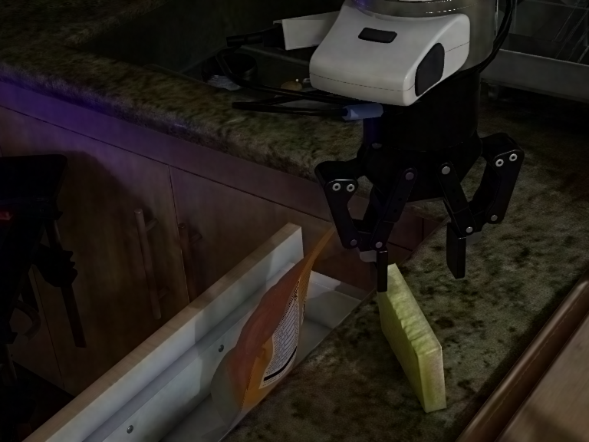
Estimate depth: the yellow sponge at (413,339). 71.2 cm.
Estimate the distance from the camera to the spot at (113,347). 164.2 cm.
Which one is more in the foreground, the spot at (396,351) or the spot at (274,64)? The spot at (396,351).
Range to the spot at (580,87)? 103.2 cm.
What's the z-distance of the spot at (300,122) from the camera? 114.7 cm.
